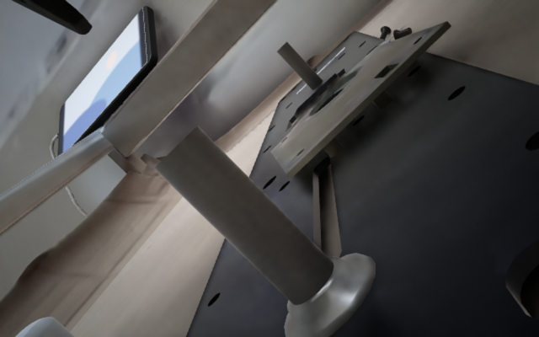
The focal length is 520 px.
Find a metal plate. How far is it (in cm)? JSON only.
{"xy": [398, 52], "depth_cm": 13.1}
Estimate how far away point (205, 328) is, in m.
0.094
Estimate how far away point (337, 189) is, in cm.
10.0
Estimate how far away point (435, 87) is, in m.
0.103
